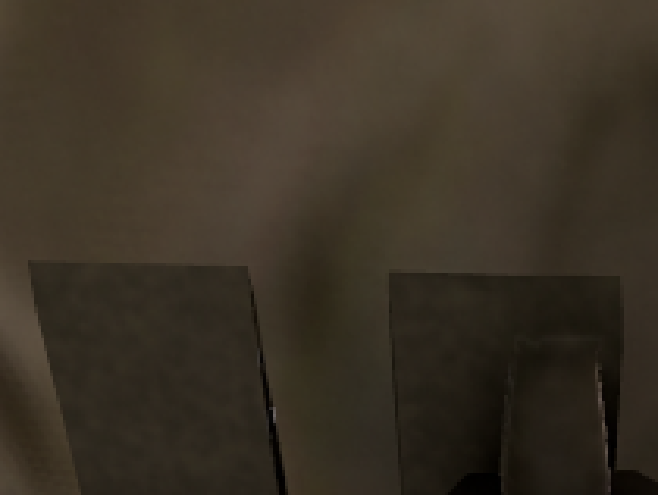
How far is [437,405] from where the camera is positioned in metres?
0.10

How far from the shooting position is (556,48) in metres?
0.15

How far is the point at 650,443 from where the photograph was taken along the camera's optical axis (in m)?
0.16

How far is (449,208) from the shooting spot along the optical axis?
0.16 metres

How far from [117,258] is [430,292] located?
0.09 metres

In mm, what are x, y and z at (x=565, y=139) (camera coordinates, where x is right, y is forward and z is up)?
(33, 152, 15)

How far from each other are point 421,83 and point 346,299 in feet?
0.12

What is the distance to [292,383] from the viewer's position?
0.18 m

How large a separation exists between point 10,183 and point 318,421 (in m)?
0.06

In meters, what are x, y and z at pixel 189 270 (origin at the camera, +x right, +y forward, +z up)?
(-0.013, 0.105, -0.002)

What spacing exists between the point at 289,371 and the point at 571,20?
0.07 m

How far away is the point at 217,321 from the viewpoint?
106 mm

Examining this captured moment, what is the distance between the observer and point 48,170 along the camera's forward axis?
172mm

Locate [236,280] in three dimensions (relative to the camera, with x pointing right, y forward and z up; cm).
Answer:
(-0.8, 10.4, -0.3)

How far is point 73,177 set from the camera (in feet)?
0.56

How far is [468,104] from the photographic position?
153 millimetres
